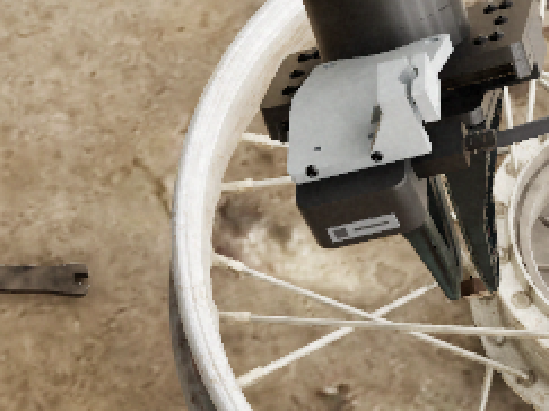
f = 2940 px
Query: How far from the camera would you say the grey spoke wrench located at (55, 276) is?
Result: 1.36 metres
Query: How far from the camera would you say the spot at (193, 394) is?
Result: 1.28 metres
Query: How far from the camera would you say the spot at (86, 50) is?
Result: 1.44 metres
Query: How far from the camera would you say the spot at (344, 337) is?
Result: 1.34 metres
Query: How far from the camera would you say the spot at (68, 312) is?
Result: 1.35 metres
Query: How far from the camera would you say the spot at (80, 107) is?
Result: 1.42 metres
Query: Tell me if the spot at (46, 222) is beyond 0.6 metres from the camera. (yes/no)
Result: Yes
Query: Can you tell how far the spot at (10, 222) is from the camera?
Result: 1.38 metres
